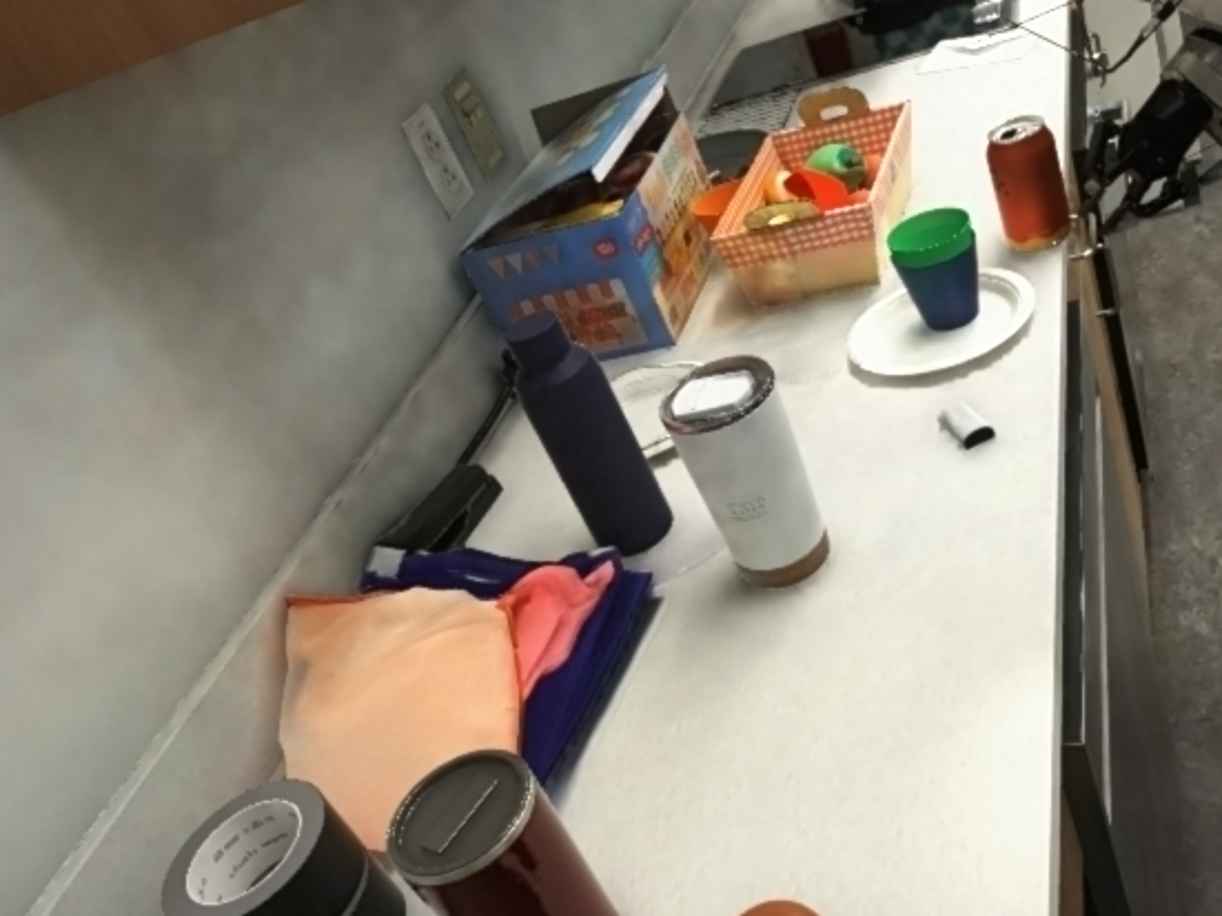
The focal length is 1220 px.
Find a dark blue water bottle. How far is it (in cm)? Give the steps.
Location: (588, 466)
Opposite edges: (525, 315), (644, 551)
Size in pixels = √((644 − 525)² + (551 − 315)²) = 264 px
Real size ≈ 22.2 cm
Distance = focal length × real size / size in pixels = 1220 × 22.2 / 264 = 102.6 cm
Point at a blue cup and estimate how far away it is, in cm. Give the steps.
Location: (939, 309)
Opposite edges: (909, 295), (977, 274)
Size in pixels = √((977 − 909)² + (295 − 274)²) = 71 px
Real size ≈ 6.5 cm
Distance = focal length × real size / size in pixels = 1220 × 6.5 / 71 = 111.7 cm
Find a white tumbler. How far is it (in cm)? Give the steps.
Location: (757, 500)
Opposite edges: (709, 510), (806, 468)
Size in pixels = √((806 − 709)² + (510 − 468)²) = 106 px
Real size ≈ 7.8 cm
Distance = focal length × real size / size in pixels = 1220 × 7.8 / 106 = 89.8 cm
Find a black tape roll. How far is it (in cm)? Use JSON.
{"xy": [291, 912], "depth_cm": 73.3}
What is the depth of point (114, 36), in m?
0.771
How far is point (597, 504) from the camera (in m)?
1.011
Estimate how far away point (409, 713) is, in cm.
89.0
